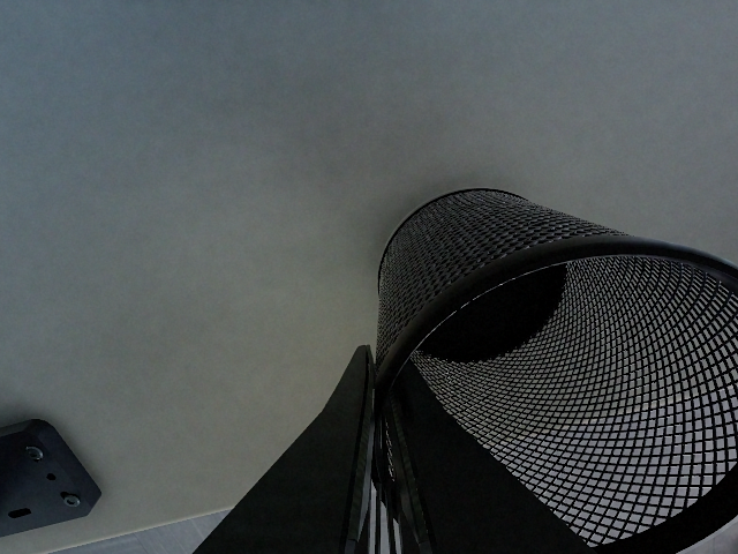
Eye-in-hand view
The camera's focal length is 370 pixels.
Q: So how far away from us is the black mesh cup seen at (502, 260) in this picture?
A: 0.068 m
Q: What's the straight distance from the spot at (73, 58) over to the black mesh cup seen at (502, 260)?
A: 0.195 m
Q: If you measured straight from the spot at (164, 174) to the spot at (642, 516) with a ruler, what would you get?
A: 0.214 m
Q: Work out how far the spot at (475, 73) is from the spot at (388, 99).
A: 0.039 m
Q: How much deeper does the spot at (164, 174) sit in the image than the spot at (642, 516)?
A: 0.073 m
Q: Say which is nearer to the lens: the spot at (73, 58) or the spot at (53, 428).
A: The spot at (73, 58)
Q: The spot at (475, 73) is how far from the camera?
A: 0.161 m
